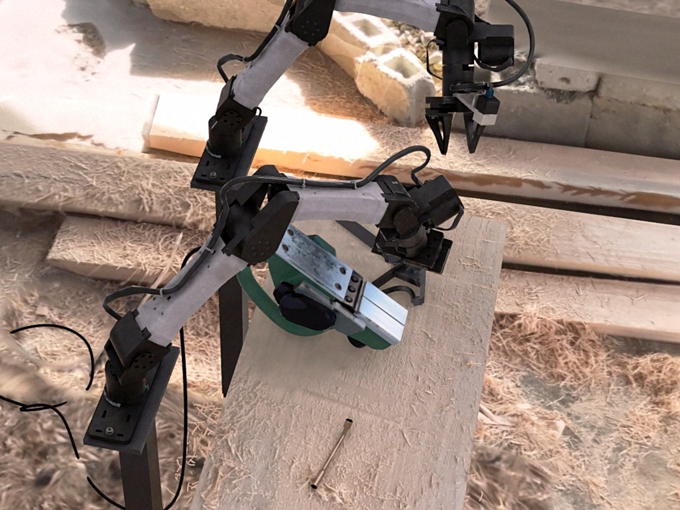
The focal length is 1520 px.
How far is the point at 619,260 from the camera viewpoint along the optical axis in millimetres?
3607

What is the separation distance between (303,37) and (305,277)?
456mm

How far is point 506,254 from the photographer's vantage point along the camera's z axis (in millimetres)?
3644

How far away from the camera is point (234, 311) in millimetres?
3178

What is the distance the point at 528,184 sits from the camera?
384.4 cm

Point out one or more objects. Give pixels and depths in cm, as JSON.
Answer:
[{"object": "black power cord", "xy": [185, 395], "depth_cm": 277.7}, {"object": "long black bar", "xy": [418, 279], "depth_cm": 266.6}, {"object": "green electric hand planer", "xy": [322, 278], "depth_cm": 245.3}]

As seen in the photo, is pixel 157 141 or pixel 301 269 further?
pixel 157 141

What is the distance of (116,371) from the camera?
2385 millimetres

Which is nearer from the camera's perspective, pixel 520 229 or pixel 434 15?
pixel 434 15

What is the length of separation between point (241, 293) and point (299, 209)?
86.1cm

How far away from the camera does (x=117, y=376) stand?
94.03 inches

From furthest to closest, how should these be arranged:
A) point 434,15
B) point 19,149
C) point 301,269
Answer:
point 19,149 > point 434,15 > point 301,269

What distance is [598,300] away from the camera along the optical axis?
3.601 metres

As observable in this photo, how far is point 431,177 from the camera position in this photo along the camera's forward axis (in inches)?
152.30

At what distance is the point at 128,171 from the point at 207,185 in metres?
0.970

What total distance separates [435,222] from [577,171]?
1482 mm

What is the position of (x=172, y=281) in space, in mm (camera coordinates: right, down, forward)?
(-260, 42, 2348)

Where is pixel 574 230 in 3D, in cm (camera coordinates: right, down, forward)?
(56.7, -6.0, 367.2)
